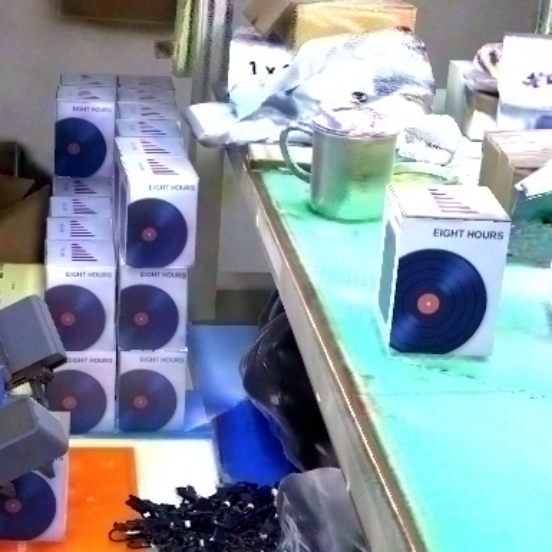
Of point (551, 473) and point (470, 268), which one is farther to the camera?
point (470, 268)

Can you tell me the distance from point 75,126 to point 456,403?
3.798ft

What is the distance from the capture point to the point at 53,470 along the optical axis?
1.550 meters

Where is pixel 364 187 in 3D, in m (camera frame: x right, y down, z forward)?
(0.096, -0.096, 1.491)

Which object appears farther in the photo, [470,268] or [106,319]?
[106,319]

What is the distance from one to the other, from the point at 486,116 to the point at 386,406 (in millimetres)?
874

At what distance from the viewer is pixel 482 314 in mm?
1165

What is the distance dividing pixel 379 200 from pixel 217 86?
63.7 cm

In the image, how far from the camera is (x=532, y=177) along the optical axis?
144.3 centimetres

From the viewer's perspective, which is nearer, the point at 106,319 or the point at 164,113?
the point at 106,319

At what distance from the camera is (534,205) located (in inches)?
54.78

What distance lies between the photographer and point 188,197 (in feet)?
5.777

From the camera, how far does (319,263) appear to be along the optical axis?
4.524 feet

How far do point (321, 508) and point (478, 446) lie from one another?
19.14 inches

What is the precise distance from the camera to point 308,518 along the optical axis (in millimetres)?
1476

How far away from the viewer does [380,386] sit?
43.86 inches

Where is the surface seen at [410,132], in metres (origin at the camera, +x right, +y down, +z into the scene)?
(0.171, -0.182, 1.751)

